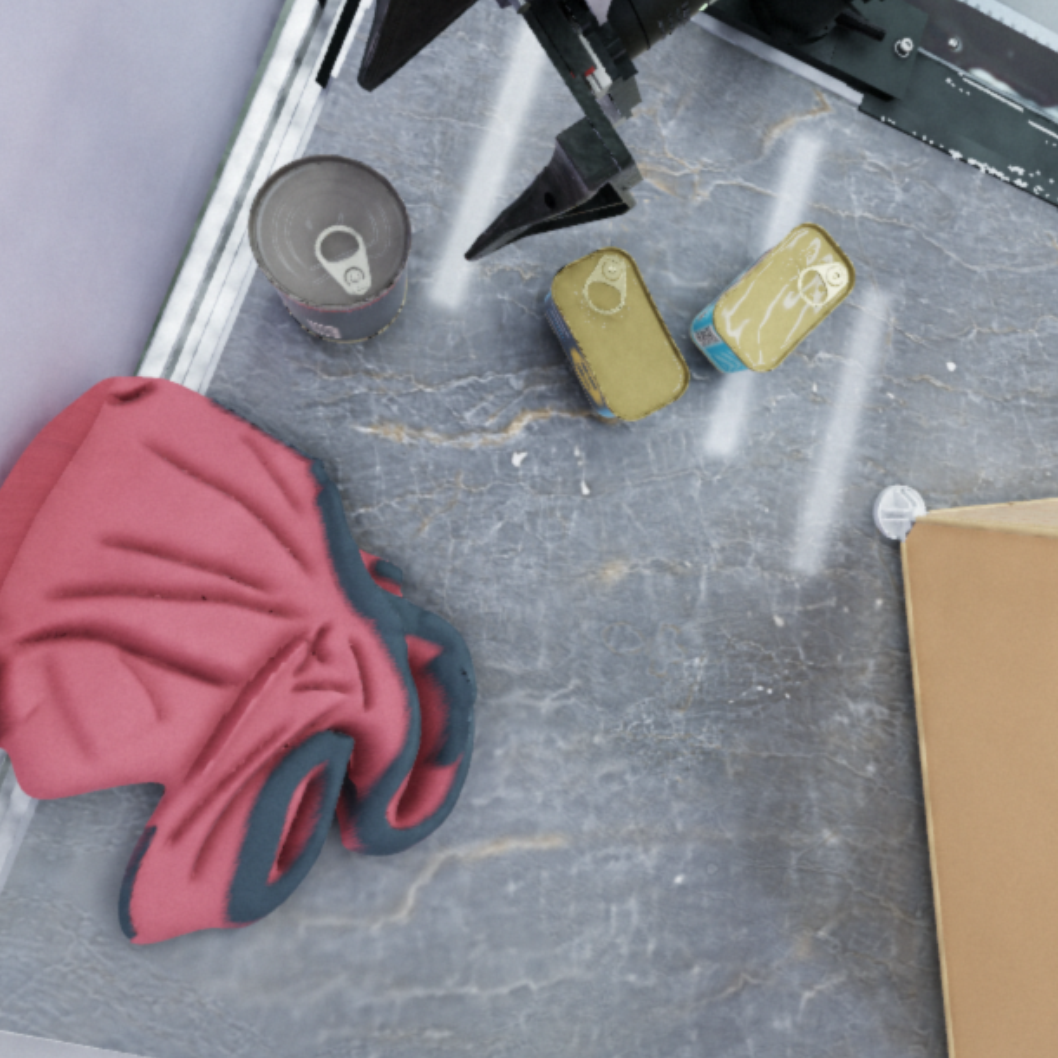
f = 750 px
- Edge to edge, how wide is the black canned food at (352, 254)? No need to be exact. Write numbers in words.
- Three inches.
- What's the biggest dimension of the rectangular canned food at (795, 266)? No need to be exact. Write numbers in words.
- Four inches.
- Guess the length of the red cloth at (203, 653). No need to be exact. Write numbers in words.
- Eleven inches.
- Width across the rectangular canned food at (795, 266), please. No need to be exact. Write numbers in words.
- Two inches.
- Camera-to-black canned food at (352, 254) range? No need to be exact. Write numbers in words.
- Fourteen inches.
